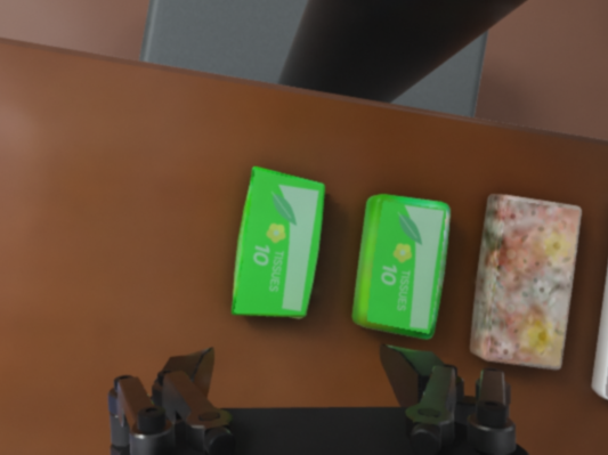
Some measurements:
(1) Where's point (219, 347) relative to the claw, left or right?
Solution: The answer is left.
(2) Find the left/right offset of the green tissue pack at (260, 257) relative to the tips of the gripper. (in mm)
Solution: Roughly 18 mm left for the green tissue pack at (260, 257).
(3) What left-right and up-down translation of the end effector aligns it with the floral rectangular box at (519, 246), leaving depth alone? (in mm)
Solution: 140 mm right and 41 mm up, then it's aligned.
(4) How do I get my jaws over to point (243, 97)? Need all three directions. (in mm)
Solution: Estimate: 29 mm left, 133 mm up and 86 mm forward.
(5) How far off is point (549, 407) from the hand's fingertips? (in mm)
Solution: About 204 mm straight-line.
